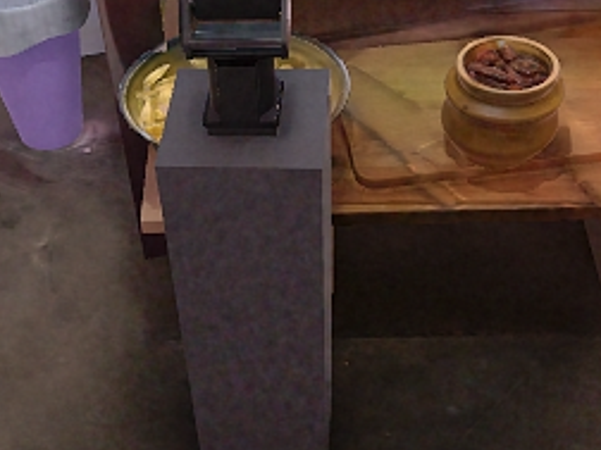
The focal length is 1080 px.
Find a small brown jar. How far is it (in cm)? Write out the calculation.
Position in the image: (475, 113)
Opposite edges: (503, 35), (503, 168)
Size in pixels = 168 − 35 = 133 px
Actual size ≈ 14.4 cm
Distance from the camera = focal length × actual size / size in pixels = 1080 × 14.4 / 133 = 116.9 cm
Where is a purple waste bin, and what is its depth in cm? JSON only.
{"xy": [48, 103], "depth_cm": 160.1}
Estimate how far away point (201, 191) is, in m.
0.92
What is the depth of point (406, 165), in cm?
120.9
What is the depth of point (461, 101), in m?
1.14
